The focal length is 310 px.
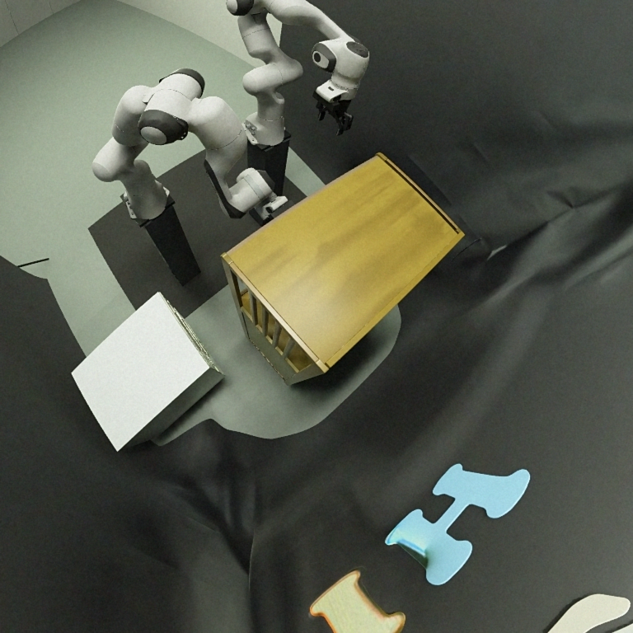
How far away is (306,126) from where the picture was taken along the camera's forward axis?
1.817 meters

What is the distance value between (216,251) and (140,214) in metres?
0.772

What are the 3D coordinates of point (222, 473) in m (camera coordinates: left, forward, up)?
(0.474, 1.385, -0.796)

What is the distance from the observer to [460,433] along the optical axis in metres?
0.758

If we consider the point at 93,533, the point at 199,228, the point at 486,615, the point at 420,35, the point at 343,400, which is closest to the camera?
the point at 486,615

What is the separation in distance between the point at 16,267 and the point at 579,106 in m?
2.759

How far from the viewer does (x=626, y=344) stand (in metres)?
0.428

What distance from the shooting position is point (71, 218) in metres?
1.667

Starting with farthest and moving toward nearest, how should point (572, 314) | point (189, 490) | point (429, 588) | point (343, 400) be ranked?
point (343, 400) > point (189, 490) > point (572, 314) > point (429, 588)

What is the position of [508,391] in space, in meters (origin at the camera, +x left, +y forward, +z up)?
(-0.541, 0.739, -0.210)

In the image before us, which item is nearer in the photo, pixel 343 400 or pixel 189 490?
pixel 189 490

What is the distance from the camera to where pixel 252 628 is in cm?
50.0

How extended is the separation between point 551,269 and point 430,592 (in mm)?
1208

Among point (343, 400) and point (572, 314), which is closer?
point (572, 314)

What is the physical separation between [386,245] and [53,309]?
6.369 ft

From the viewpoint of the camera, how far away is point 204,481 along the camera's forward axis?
1286 millimetres

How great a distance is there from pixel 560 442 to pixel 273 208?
0.979 meters

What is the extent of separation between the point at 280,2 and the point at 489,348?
134.6 centimetres

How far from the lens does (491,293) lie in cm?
142.3

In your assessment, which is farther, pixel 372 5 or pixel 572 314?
pixel 372 5

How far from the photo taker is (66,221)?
1.654 metres

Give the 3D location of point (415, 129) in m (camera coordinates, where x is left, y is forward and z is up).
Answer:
(-0.481, 1.262, 0.904)

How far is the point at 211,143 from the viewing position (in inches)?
24.72
